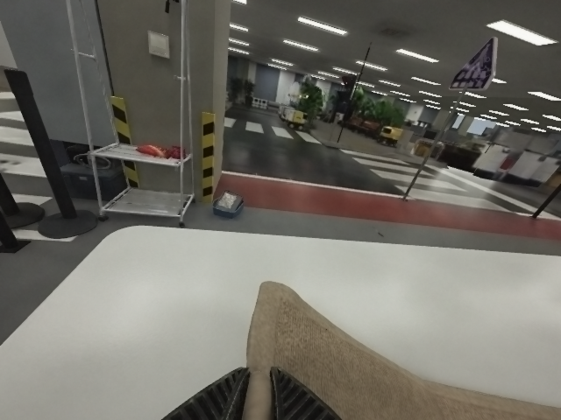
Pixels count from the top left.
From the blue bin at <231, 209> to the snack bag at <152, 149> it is 0.75 m.
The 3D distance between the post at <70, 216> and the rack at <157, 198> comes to 0.53 m.
